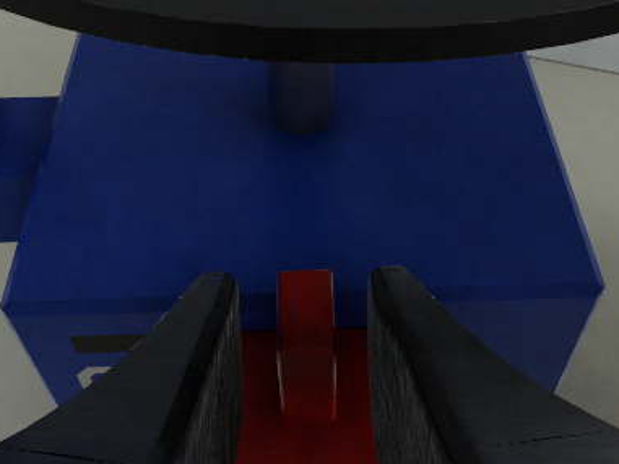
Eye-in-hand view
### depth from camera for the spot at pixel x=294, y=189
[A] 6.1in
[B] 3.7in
A

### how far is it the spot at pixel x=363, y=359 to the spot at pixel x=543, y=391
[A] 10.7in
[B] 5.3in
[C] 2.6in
C

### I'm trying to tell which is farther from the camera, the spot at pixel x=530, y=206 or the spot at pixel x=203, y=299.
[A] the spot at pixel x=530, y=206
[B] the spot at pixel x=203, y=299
A

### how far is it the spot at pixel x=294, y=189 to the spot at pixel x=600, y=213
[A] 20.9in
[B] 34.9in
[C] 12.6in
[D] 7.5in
D

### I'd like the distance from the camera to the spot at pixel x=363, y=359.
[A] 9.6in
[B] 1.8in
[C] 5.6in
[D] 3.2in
C

